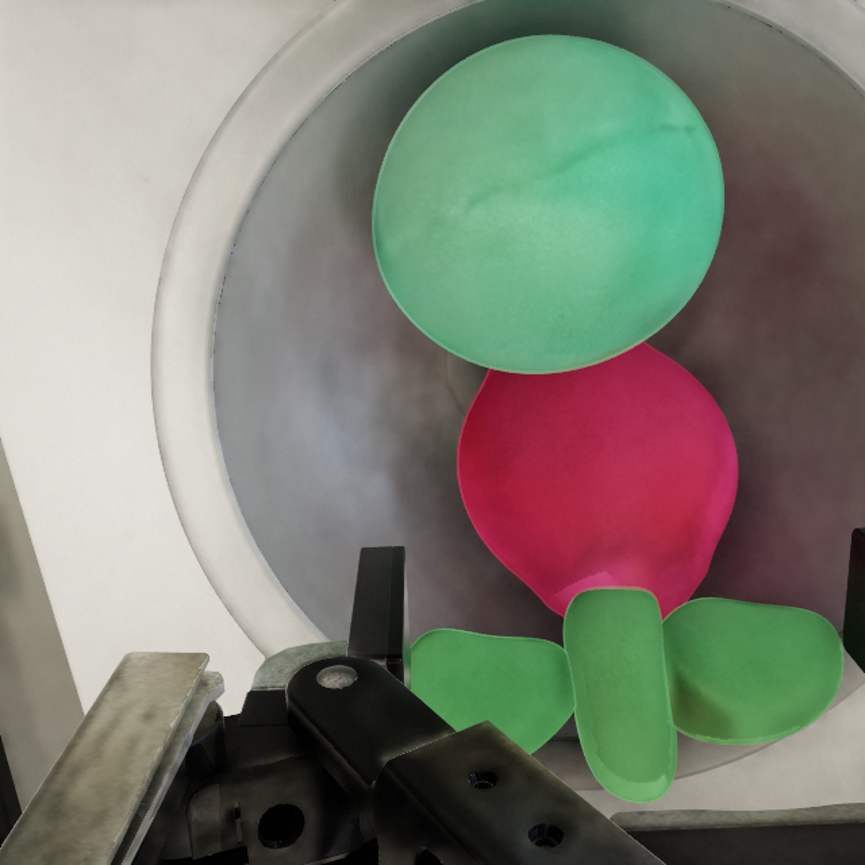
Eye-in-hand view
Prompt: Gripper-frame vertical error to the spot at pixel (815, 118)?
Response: 7.3 centimetres up.

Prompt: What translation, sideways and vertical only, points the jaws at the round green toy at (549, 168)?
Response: 1.1 centimetres to the left, 6.5 centimetres up.

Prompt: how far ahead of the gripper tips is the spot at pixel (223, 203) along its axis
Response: About 3.3 centimetres.

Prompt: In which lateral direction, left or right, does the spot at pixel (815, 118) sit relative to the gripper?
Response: Right.

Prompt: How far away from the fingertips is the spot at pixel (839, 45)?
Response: About 10.4 centimetres.

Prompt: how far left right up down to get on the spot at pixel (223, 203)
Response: 6.8 centimetres to the left, 5.9 centimetres up.

